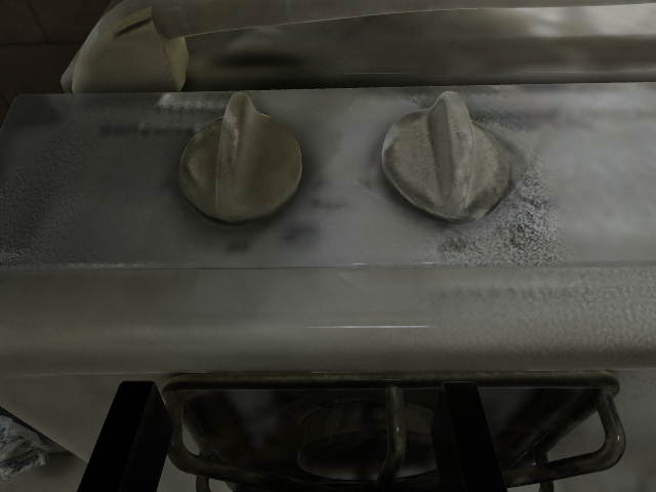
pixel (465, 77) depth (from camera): 24.9 cm
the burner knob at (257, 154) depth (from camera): 19.6 cm
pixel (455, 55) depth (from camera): 25.6 cm
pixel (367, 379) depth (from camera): 21.3 cm
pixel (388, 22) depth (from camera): 28.2 cm
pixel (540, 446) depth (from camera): 29.4 cm
